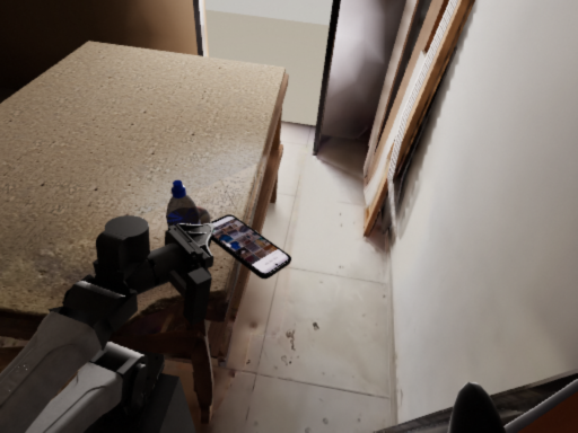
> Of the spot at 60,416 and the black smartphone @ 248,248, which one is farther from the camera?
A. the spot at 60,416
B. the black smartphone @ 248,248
B
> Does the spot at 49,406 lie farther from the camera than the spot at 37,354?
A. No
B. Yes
B
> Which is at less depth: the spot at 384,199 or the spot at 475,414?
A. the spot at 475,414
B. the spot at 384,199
A
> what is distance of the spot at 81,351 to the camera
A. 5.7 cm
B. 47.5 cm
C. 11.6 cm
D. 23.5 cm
B
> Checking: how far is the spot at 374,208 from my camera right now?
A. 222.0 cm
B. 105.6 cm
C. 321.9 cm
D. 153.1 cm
A
